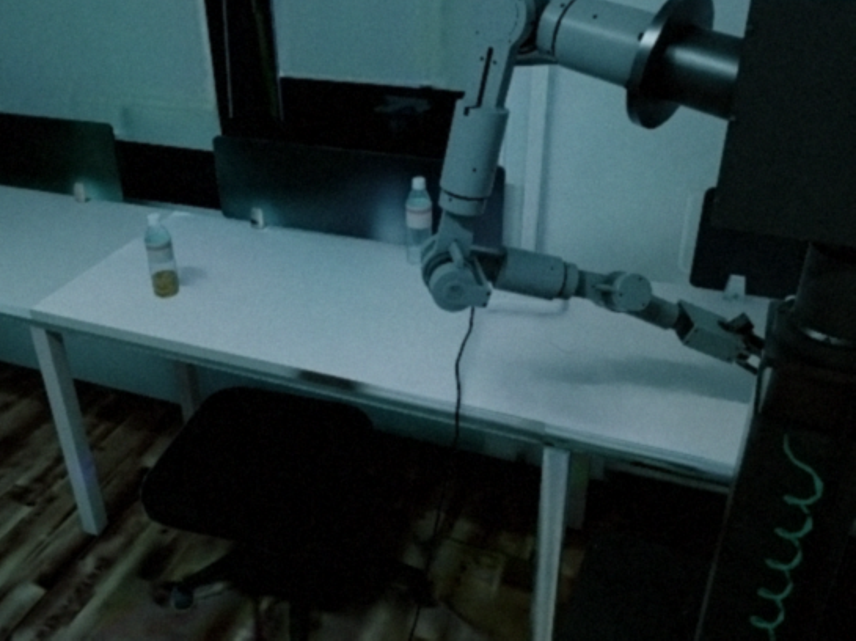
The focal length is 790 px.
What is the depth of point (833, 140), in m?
0.815
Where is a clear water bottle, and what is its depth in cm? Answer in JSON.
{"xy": [413, 230], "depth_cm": 190.9}
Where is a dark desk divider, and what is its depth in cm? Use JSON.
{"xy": [62, 145], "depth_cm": 236.5}
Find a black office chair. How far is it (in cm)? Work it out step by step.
Pixel: (255, 462)
Opposite edges: (233, 386), (303, 603)
Apparent size = √((303 - 233)² + (603 - 386)²) = 228 px
Actual size ≈ 56.0 cm
Depth = focal length · actual size / apparent size = 790 · 56.0 / 228 = 194.0 cm
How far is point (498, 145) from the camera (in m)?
1.072
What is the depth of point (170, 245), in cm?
181.8
